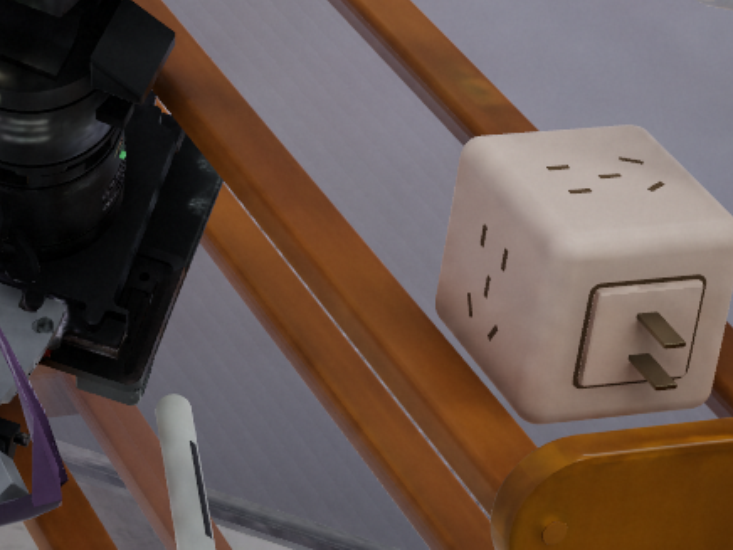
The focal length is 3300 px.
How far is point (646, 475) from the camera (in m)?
0.826
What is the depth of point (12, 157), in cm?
101.2
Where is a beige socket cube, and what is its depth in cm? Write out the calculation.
Position in the image: (537, 232)
Opposite edges: (578, 128), (600, 418)
Size in the image = √((600 − 578)² + (418 − 128)²) = 291 px
True size ≈ 7.9 cm
Depth = focal length × true size ÷ size in the image = 3300 × 7.9 ÷ 291 = 89.6 cm
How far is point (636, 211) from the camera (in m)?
0.859
